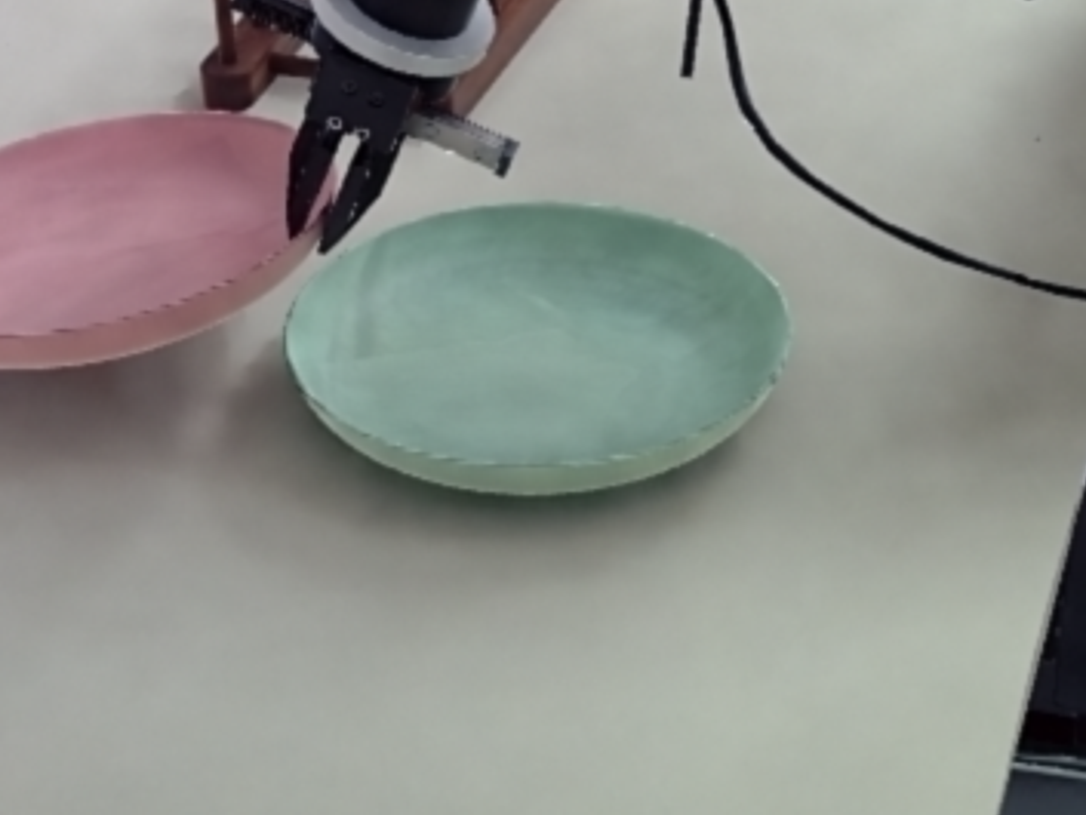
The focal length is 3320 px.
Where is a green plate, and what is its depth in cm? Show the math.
Position in the image: (678, 333)
Opposite edges: (283, 347), (790, 347)
Apparent span = 790 - 283 = 507 px
Physical span ≈ 19.1 cm
Depth = focal length × physical span / apparent span = 3320 × 19.1 / 507 = 125.1 cm
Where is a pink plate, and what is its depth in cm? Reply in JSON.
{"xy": [124, 229], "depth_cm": 131.8}
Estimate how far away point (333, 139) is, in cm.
122.4
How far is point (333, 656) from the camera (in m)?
1.121
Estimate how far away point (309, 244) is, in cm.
123.8
